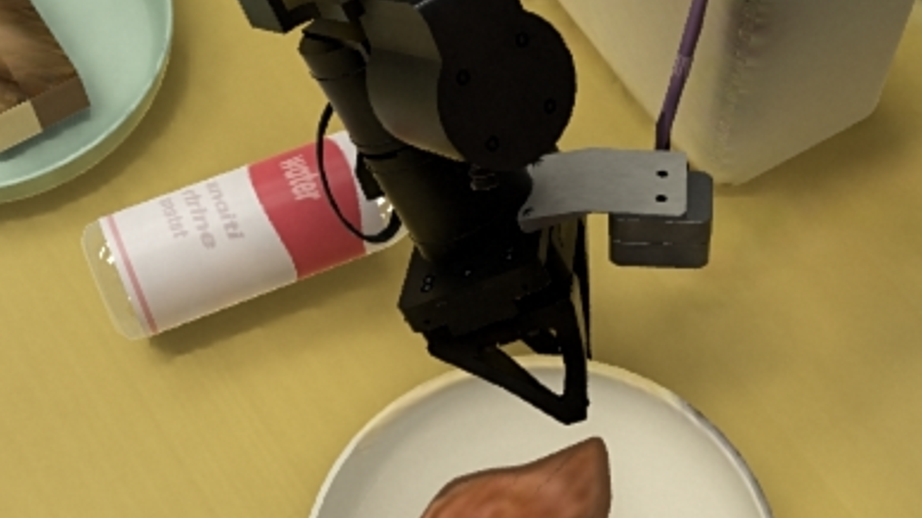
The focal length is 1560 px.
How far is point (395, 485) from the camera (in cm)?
71.8
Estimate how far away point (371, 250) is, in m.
0.757
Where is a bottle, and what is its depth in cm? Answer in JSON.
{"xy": [188, 257], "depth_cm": 71.9}
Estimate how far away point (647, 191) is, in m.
0.638
